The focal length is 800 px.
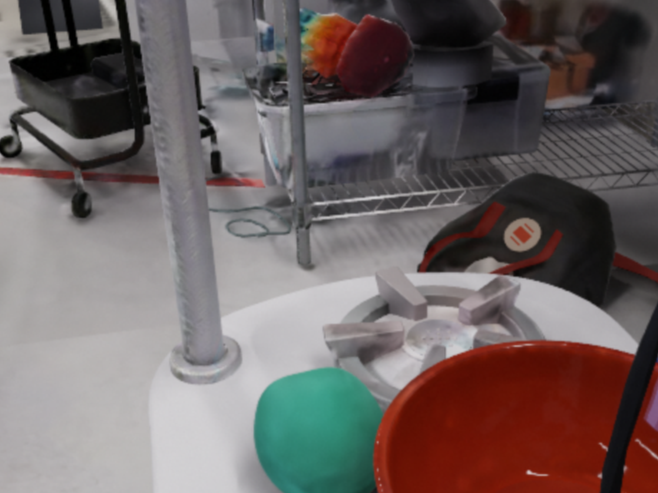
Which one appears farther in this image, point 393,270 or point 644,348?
point 393,270

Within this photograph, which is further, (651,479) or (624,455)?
(651,479)

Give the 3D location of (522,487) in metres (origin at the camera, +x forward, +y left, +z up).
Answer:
(0.368, -0.089, -0.111)

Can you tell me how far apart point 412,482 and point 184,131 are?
209 mm

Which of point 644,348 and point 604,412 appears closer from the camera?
point 644,348

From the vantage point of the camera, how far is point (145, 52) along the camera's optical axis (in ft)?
1.307

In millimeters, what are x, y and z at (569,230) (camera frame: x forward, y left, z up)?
(1306, -392, 27)

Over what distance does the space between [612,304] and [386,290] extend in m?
0.902

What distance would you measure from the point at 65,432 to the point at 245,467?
75.2cm

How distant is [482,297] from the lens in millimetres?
509

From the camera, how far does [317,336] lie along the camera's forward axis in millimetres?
521

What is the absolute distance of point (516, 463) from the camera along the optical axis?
0.375 meters

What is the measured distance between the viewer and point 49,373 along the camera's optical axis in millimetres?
1205

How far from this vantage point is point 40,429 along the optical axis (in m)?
1.097

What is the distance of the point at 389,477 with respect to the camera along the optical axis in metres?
0.311

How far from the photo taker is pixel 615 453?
220mm
